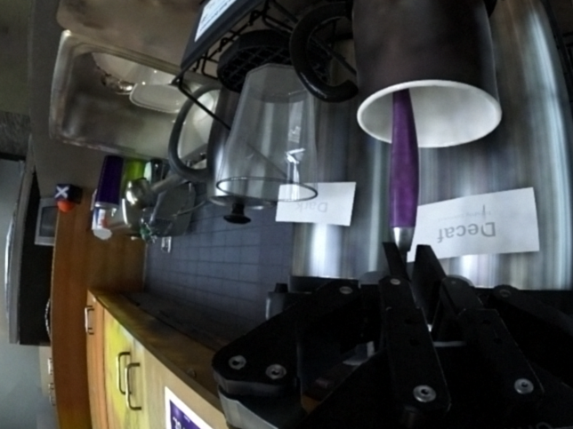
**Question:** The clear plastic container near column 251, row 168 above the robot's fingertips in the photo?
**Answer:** yes

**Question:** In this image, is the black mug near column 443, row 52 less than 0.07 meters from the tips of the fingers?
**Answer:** no

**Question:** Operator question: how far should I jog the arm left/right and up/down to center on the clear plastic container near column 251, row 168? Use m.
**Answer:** left: 0.101 meters; up: 0.024 meters

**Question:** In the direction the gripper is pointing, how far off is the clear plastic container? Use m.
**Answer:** approximately 0.114 meters

